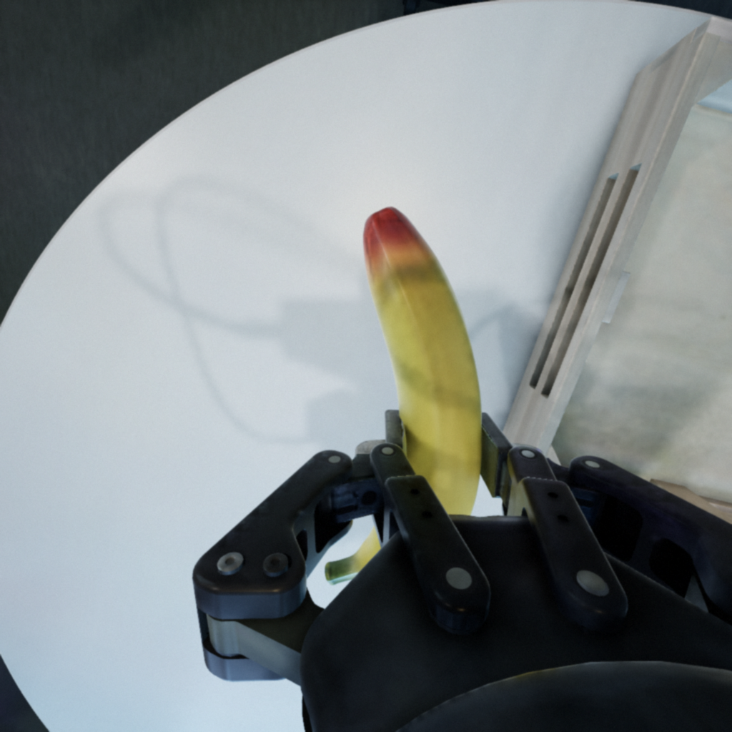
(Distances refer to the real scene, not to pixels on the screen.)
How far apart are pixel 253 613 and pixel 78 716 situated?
0.554 metres

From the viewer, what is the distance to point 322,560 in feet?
1.088

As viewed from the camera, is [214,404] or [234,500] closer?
[214,404]

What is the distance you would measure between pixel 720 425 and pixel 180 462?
44.9 cm

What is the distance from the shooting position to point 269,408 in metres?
0.293

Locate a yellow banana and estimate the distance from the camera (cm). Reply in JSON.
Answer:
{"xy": [435, 376], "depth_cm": 13.2}

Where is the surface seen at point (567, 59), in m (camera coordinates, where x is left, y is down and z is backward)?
(-0.129, -0.196, -0.226)

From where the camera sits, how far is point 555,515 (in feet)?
0.281

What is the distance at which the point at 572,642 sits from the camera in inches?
2.49

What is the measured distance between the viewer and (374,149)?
24.2 centimetres

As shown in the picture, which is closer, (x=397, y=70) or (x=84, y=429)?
(x=397, y=70)

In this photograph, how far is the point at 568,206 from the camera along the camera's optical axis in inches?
9.79

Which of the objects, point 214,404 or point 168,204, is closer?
point 168,204

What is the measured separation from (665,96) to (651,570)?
0.796 feet

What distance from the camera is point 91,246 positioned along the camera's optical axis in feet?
0.861

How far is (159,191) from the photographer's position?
252mm

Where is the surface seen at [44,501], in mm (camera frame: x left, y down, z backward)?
(292, 123, -321)

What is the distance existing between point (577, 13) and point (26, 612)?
0.679 m
